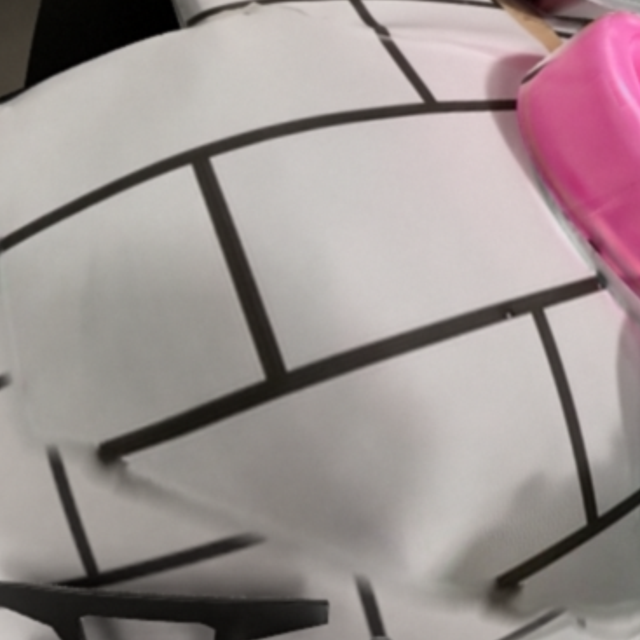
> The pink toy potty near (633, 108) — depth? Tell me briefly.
Roughly 0.091 m.
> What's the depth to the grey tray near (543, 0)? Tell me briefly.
The grey tray near (543, 0) sits about 0.161 m away.
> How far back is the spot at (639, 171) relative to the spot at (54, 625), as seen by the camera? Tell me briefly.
About 0.030 m.
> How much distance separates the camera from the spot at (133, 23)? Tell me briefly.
About 0.548 m from the camera.
